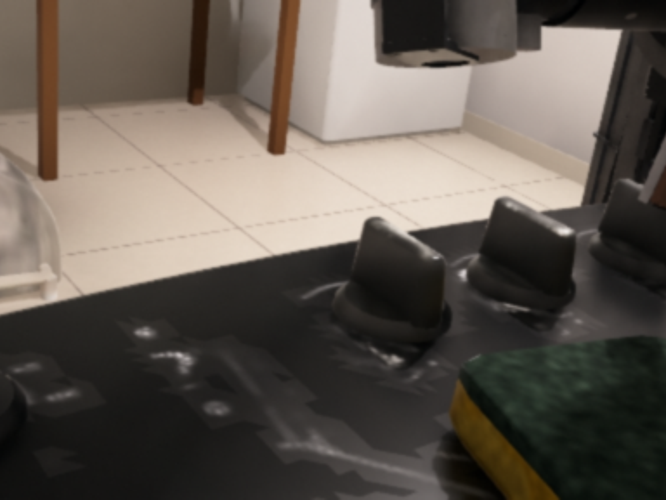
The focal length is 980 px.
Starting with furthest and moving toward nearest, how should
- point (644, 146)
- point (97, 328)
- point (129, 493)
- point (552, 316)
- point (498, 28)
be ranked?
point (644, 146) → point (498, 28) → point (552, 316) → point (97, 328) → point (129, 493)

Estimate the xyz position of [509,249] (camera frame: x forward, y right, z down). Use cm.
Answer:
(36.9, 6.6, 0.0)

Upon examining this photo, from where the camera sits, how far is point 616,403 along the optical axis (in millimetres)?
260

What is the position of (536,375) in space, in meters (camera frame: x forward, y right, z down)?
(0.268, 0.056, 0.034)

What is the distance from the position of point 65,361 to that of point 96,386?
0.016m

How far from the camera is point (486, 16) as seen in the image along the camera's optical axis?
63.7 centimetres

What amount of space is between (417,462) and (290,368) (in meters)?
0.054

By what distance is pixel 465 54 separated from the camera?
64.8cm

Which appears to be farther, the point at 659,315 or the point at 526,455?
the point at 659,315

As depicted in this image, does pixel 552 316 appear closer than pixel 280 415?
No

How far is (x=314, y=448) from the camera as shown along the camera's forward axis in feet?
0.867

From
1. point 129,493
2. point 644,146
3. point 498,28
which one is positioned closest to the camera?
point 129,493

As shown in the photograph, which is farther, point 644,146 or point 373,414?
point 644,146

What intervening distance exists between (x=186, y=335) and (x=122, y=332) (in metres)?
0.020

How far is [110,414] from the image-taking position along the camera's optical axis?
0.878 ft

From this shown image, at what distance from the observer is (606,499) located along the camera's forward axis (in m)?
0.222

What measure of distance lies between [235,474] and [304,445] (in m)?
0.023

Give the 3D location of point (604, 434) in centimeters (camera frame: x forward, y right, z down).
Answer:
(24.6, 6.8, 4.6)

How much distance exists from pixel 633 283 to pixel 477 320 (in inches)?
3.20

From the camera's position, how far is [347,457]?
263mm

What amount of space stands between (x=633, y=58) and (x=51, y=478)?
3.234 ft

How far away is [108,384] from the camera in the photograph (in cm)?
28.0

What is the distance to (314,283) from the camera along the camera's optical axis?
35.4 cm
